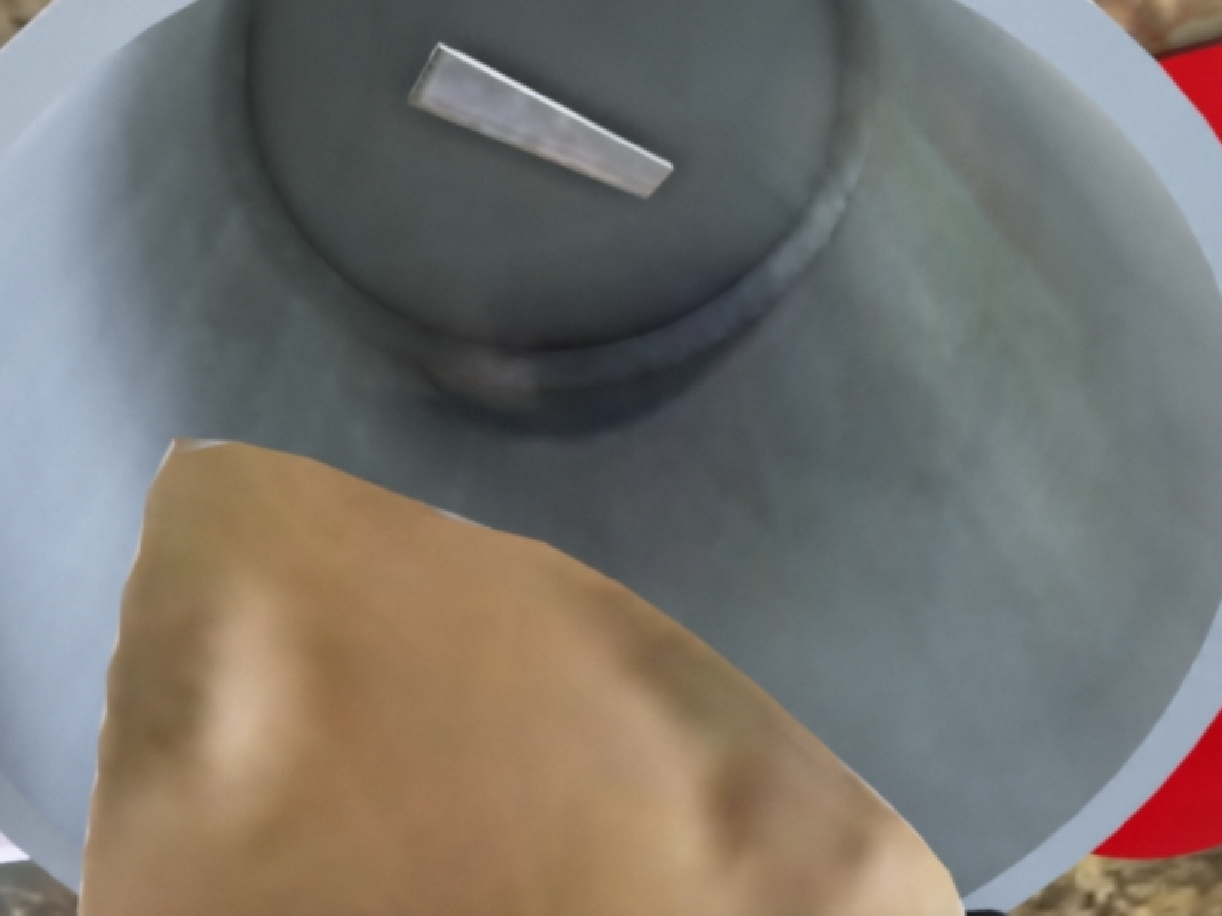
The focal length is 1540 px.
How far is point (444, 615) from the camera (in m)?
0.092
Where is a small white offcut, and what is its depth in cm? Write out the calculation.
Pixel: (443, 89)
Endpoints: (421, 71), (655, 188)
Apparent span = sqrt((655 - 421)**2 + (188 - 71)**2) = 262 px
True span ~ 3.7 cm
Depth = focal length * true span / apparent span = 1540 * 3.7 / 262 = 21.7 cm
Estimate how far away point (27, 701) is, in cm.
14.2
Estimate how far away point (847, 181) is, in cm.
22.0
